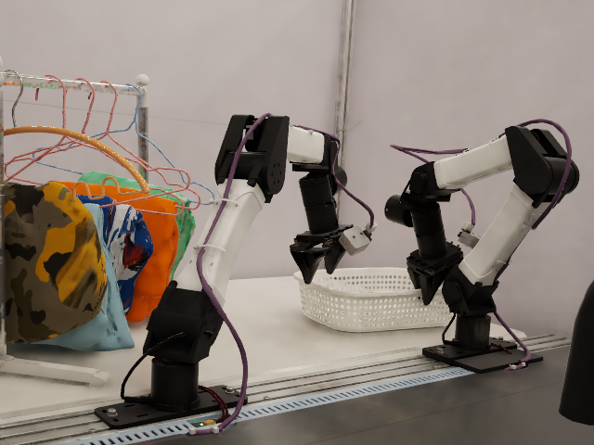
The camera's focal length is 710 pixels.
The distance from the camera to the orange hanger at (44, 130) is 3.4 feet.
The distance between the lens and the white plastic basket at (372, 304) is 4.6 feet.
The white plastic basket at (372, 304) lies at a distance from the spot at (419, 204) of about 0.7 feet.
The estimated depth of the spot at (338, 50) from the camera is 6.7 feet.
